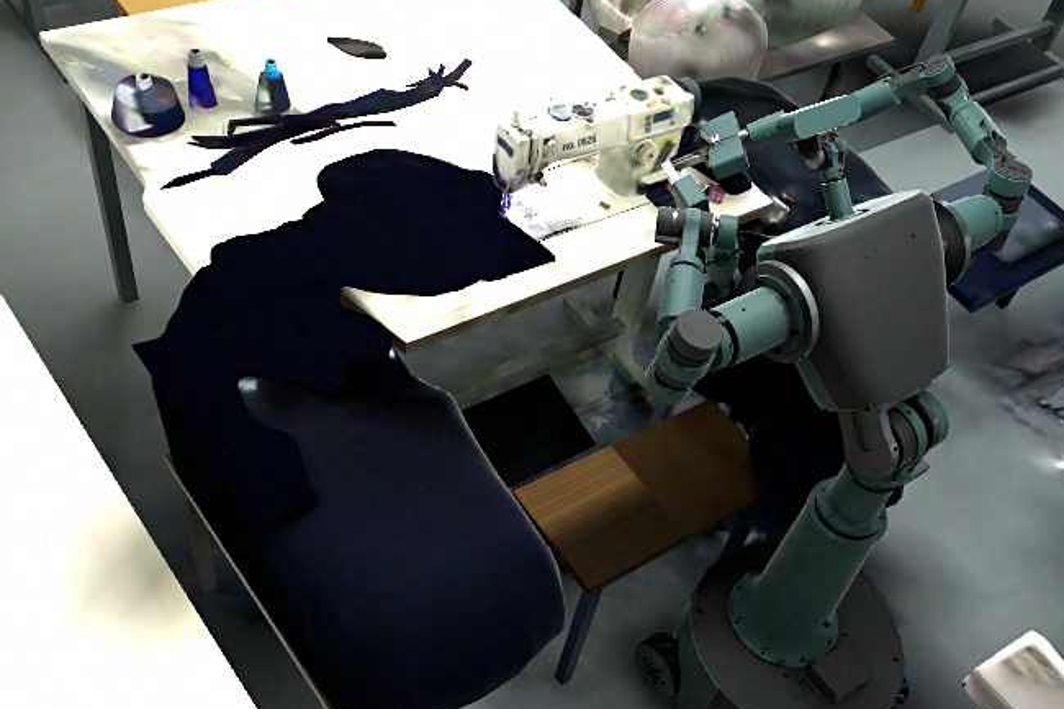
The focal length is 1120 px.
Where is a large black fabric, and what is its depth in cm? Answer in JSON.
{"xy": [270, 298], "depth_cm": 207.0}
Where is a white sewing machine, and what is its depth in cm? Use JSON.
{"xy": [526, 207], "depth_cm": 237.0}
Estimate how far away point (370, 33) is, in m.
2.631
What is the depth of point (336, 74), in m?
2.511
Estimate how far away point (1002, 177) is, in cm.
200.5
